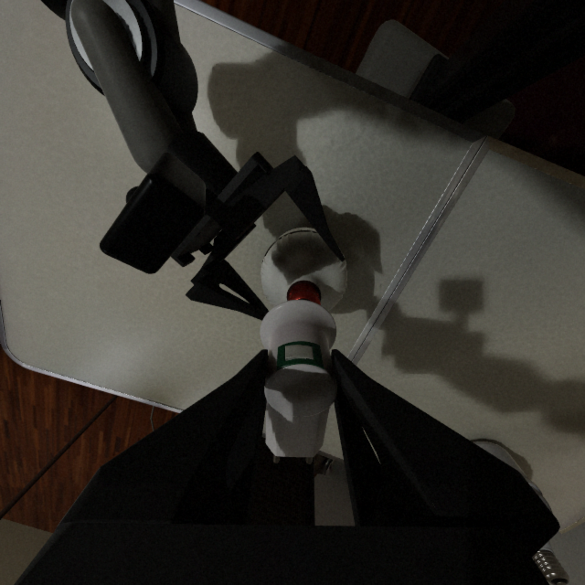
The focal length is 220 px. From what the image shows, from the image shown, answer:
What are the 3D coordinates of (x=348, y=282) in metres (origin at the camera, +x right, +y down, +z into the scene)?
(0.085, -0.015, 0.330)

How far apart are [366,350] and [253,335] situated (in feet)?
0.636

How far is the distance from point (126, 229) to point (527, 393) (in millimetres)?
574

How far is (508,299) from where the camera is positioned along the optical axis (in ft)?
1.040

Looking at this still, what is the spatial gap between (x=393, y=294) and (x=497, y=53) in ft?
1.299

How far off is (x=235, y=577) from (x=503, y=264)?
412 millimetres

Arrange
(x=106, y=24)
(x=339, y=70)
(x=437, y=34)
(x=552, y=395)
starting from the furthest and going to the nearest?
(x=437, y=34) > (x=552, y=395) > (x=339, y=70) > (x=106, y=24)

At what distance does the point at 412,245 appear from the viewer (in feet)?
1.000

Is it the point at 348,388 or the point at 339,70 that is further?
the point at 339,70

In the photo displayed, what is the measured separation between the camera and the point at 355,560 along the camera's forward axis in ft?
0.096

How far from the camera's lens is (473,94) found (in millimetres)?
418

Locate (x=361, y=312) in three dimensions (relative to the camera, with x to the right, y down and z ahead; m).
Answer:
(0.110, 0.031, 0.347)

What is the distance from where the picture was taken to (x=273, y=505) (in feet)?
1.860

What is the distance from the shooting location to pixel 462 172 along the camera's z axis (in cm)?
26.9

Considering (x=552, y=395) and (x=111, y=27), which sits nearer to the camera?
(x=111, y=27)

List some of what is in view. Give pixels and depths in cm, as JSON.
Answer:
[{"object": "white plug adapter", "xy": [287, 345], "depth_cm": 10.1}]

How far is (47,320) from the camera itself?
0.381 m

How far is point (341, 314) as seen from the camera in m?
0.351
